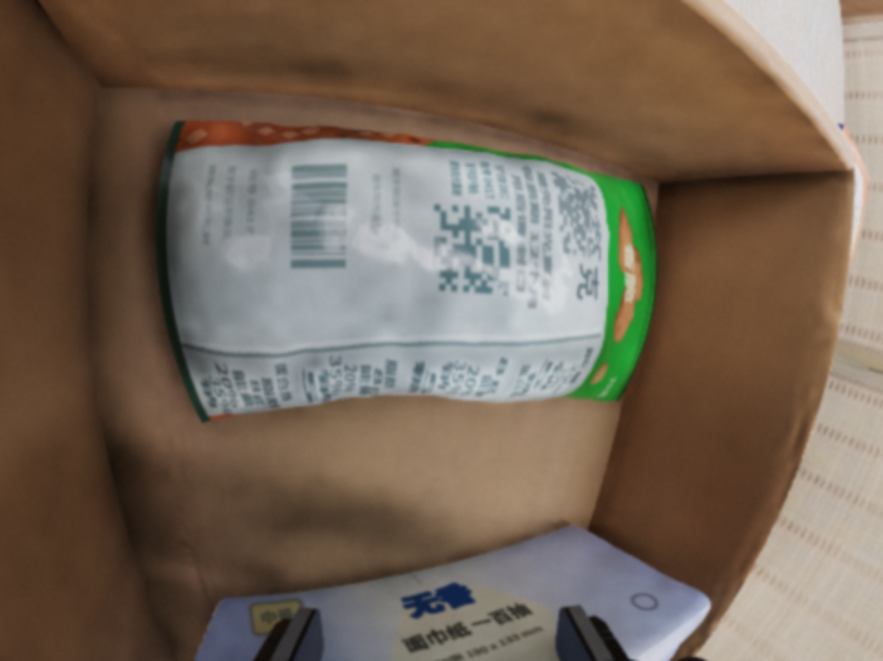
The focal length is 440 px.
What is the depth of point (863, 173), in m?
0.213
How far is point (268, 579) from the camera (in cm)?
16.0
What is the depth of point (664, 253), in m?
0.193
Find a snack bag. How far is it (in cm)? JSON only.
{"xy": [554, 312], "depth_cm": 13.6}
